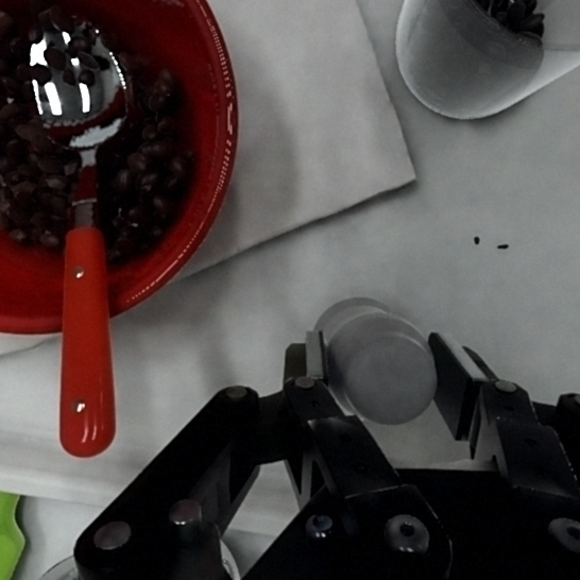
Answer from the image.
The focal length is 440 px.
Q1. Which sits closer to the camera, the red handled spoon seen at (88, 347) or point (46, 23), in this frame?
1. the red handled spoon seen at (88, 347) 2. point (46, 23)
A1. 1

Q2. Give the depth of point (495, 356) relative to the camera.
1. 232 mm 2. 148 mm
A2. 1

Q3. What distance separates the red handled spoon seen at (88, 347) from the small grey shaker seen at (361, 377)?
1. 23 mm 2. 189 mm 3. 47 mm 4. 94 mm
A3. 4

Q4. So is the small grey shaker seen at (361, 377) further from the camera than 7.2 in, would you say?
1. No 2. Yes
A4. 1

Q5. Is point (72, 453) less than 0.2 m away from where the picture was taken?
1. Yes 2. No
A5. 1

